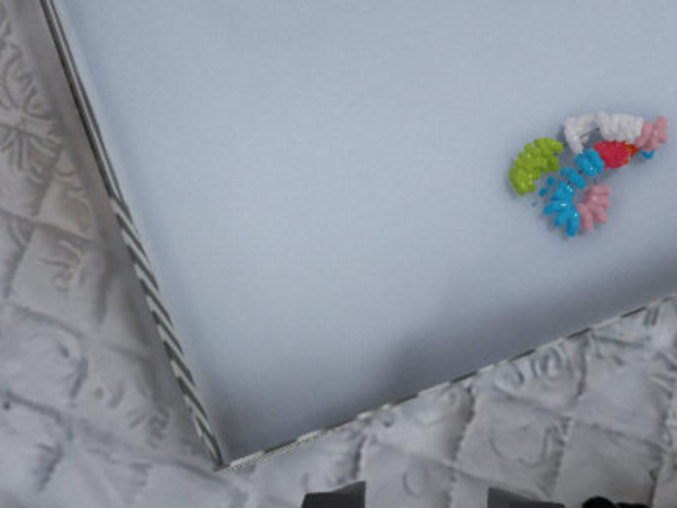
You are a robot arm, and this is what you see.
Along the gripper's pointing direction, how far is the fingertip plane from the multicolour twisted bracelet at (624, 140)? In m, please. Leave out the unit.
0.132
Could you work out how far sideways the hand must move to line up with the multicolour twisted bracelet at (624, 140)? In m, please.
0.080 to the right
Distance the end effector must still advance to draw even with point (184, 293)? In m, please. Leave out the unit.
0.123
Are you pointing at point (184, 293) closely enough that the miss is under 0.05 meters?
no
